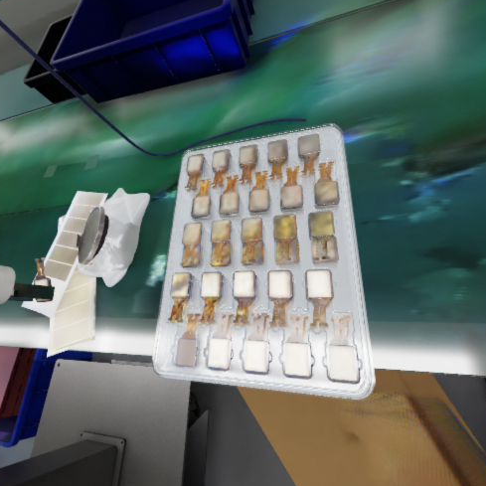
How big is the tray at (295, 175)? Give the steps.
Actual span: about 38.8 cm
Edges: (260, 390), (291, 130)
Apparent span = sqrt((291 - 260)^2 + (390 - 130)^2) = 262 px
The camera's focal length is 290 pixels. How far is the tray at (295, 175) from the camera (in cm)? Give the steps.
Distance from the camera = focal length * actual span / apparent span = 290 * 38.8 / 262 = 42.9 cm
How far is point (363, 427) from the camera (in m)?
0.72
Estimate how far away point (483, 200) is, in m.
0.41
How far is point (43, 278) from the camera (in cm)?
46.9
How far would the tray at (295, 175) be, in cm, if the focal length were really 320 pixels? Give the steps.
Distance from the camera = focal length * actual span / apparent span = 320 * 38.8 / 262 = 47.4 cm
